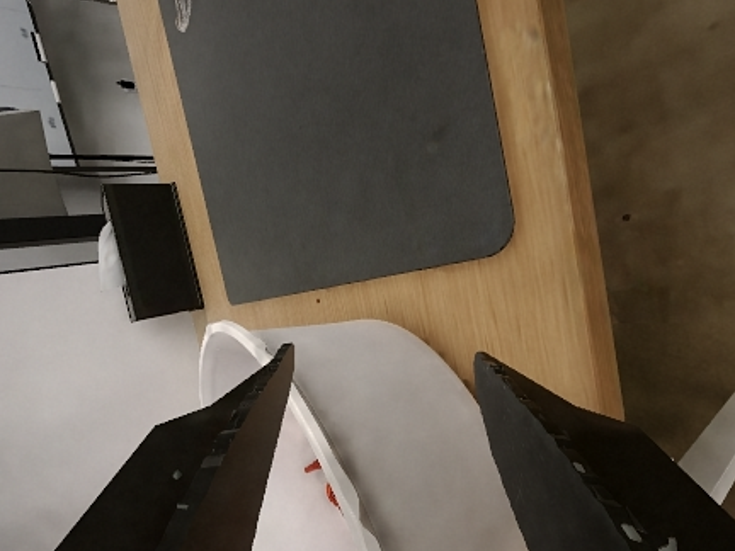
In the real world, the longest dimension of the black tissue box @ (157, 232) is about 200 millimetres.
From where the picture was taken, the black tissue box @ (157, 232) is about 544 millimetres away.
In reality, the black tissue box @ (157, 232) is 135 millimetres wide.
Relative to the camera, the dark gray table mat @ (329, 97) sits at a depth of 219 millimetres.
